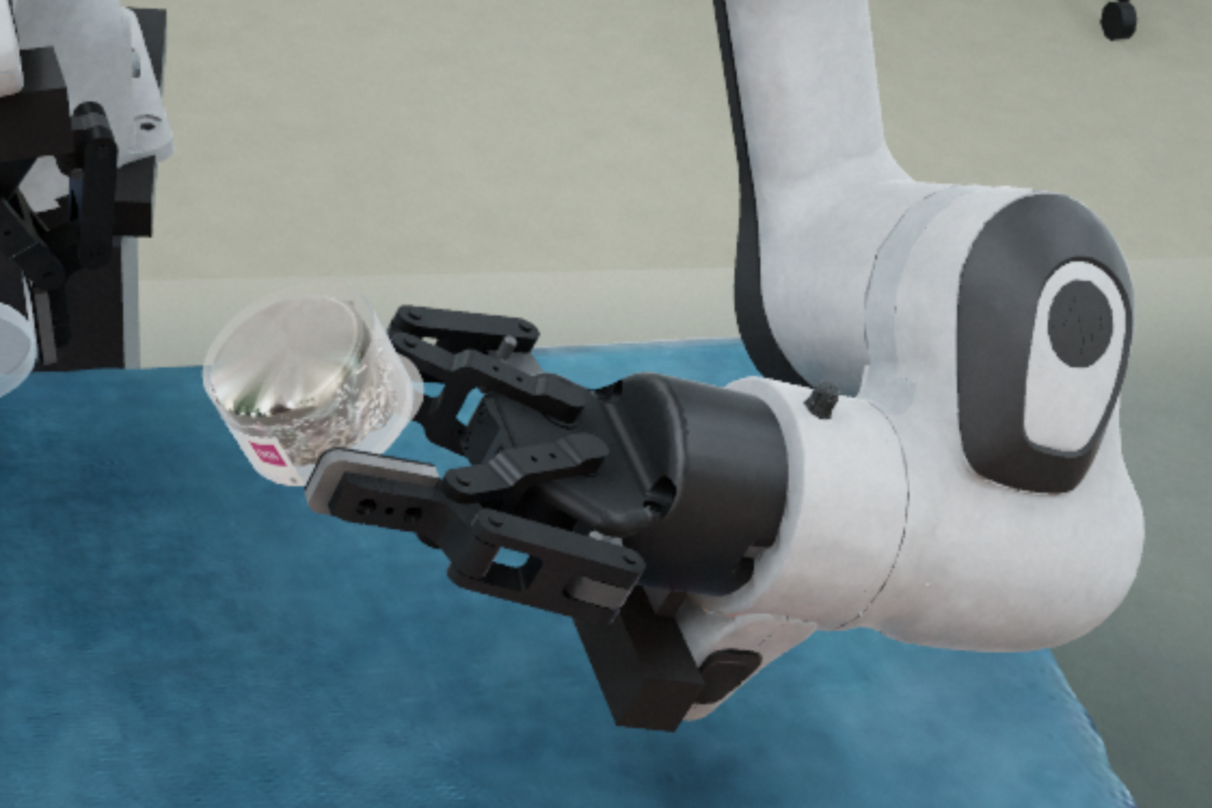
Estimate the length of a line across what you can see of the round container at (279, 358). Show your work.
Physical size ≈ 5.2 cm
Edge pixels: (211, 393), (362, 317)
Size in pixels = sqrt((362 - 211)^2 + (393 - 317)^2) = 169 px
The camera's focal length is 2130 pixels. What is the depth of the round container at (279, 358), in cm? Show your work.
Depth = focal length * physical size / size in pixels = 2130 * 5.2 / 169 = 65.5 cm
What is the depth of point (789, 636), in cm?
77.7
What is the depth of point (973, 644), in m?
0.817
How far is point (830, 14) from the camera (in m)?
0.844
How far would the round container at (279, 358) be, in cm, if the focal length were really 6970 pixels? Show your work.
Depth = focal length * physical size / size in pixels = 6970 * 5.2 / 169 = 214.5 cm
